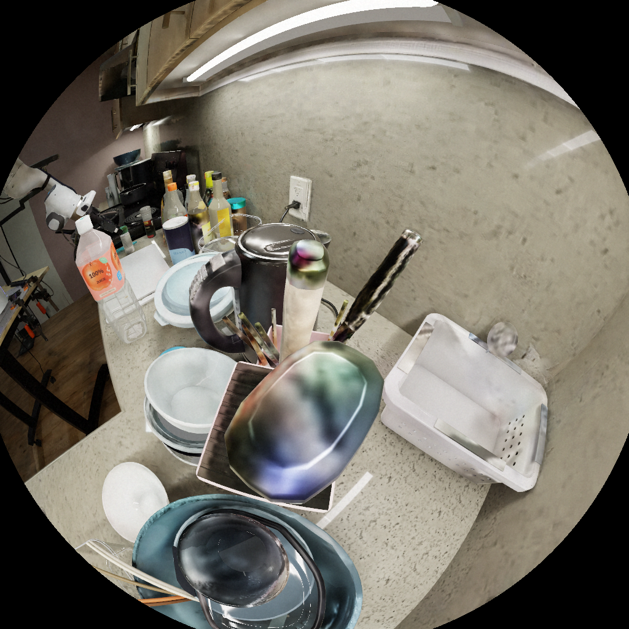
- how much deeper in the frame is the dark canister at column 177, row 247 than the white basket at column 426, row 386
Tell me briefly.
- I'd say 0.179 meters.
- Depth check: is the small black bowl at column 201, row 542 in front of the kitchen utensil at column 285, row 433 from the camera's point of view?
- No.
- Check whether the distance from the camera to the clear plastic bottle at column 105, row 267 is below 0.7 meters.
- Yes.
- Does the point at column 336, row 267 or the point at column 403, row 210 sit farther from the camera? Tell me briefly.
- I'd go with the point at column 336, row 267.
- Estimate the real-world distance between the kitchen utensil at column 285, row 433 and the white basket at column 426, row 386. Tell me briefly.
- Estimated: 0.484 meters.
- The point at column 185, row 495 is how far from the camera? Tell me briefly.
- Looks like 0.243 meters.
